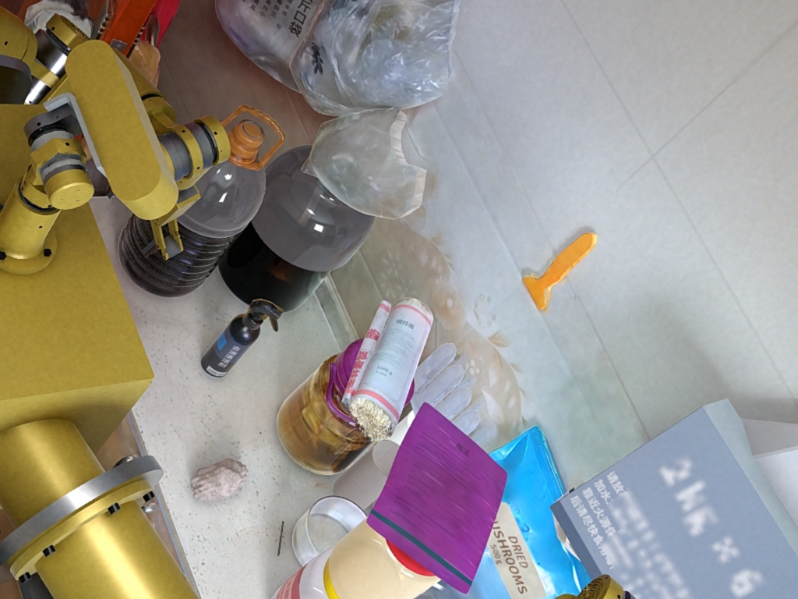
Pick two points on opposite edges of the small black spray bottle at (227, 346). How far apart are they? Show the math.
Real size ≈ 5.0 cm
Endpoints: (217, 337), (241, 357)
Size in pixels = sqrt((241 - 217)^2 + (357 - 337)^2) = 31 px
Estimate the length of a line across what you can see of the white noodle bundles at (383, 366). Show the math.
Real size ≈ 9.3 cm
Endpoints: (357, 357), (413, 377)
Size in pixels = sqrt((413 - 357)^2 + (377 - 357)^2) = 59 px
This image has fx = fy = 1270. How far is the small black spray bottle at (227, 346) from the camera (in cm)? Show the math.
Depth = focal length * real size / size in pixels = 1270 * 5.0 / 31 = 204.8 cm
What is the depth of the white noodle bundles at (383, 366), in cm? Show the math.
Depth = focal length * real size / size in pixels = 1270 * 9.3 / 59 = 200.2 cm
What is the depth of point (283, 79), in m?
2.127
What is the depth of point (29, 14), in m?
1.978
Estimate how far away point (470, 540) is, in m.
1.662
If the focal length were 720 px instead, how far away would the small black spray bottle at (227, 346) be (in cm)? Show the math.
Depth = focal length * real size / size in pixels = 720 * 5.0 / 31 = 116.1 cm
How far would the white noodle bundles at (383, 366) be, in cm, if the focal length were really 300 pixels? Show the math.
Depth = focal length * real size / size in pixels = 300 * 9.3 / 59 = 47.3 cm
